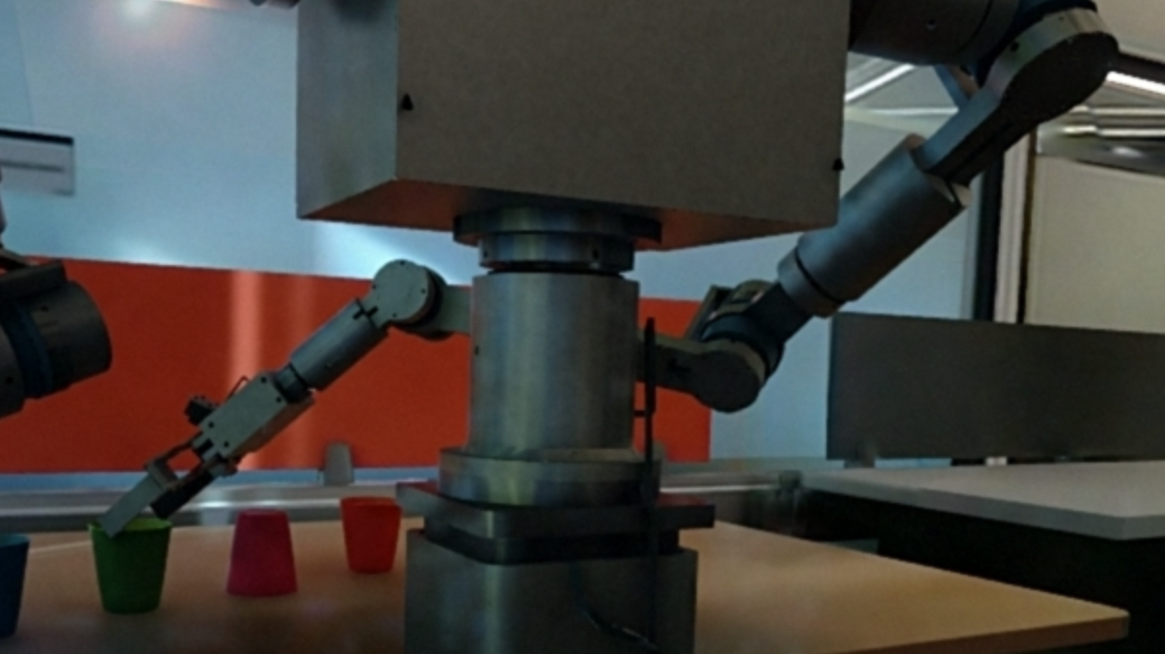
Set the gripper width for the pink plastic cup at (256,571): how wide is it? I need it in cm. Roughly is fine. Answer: 7 cm
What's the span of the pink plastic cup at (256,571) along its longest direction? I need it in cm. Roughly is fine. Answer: 9 cm
